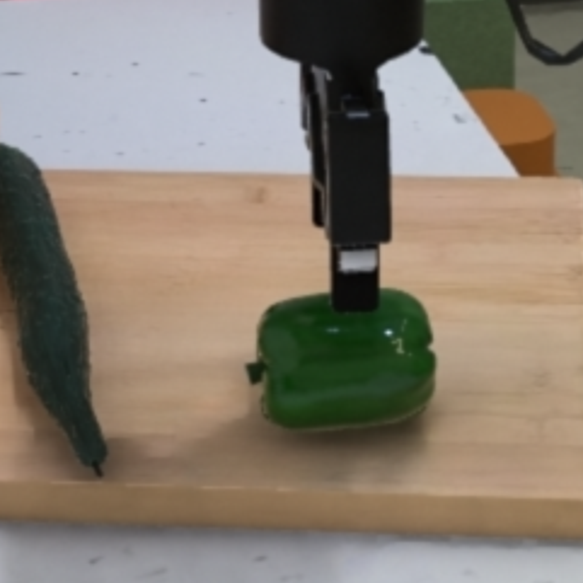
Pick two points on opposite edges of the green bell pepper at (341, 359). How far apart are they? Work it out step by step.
Actual size ≈ 9.2 cm
Opposite edges: (244, 367), (435, 353)
Apparent size = sqrt((435 - 244)^2 + (367 - 353)^2) = 192 px
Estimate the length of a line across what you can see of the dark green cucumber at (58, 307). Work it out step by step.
Actual size ≈ 3.6 cm
Opposite edges: (17, 319), (84, 300)
Apparent size = sqrt((84 - 17)^2 + (319 - 300)^2) = 70 px
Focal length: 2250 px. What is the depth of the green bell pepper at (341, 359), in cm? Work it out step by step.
Distance from the camera = focal length * actual size / apparent size = 2250 * 9.2 / 192 = 107.8 cm
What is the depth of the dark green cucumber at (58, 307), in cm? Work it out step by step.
Distance from the camera = focal length * actual size / apparent size = 2250 * 3.6 / 70 = 115.7 cm
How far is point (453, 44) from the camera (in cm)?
208.0
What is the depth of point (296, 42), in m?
0.985
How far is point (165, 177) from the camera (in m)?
1.360
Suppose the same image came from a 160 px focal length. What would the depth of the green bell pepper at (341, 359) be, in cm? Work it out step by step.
Distance from the camera = focal length * actual size / apparent size = 160 * 9.2 / 192 = 7.7 cm
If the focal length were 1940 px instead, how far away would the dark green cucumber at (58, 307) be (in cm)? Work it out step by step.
Distance from the camera = focal length * actual size / apparent size = 1940 * 3.6 / 70 = 99.8 cm
